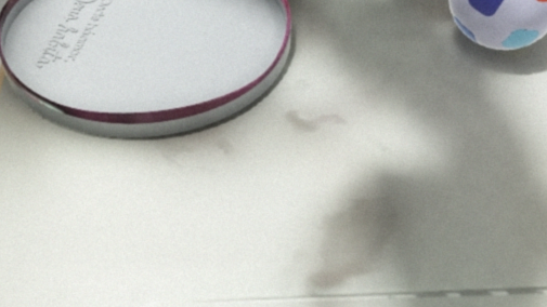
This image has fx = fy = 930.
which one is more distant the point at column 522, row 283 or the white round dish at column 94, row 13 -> The white round dish at column 94, row 13
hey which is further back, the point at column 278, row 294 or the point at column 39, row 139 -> The point at column 39, row 139
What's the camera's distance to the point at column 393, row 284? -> 440 mm
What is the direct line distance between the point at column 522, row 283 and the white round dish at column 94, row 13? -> 309 mm
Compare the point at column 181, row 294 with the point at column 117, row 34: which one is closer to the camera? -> The point at column 181, row 294
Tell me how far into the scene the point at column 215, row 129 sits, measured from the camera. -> 515 mm
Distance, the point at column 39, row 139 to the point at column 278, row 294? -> 166 mm
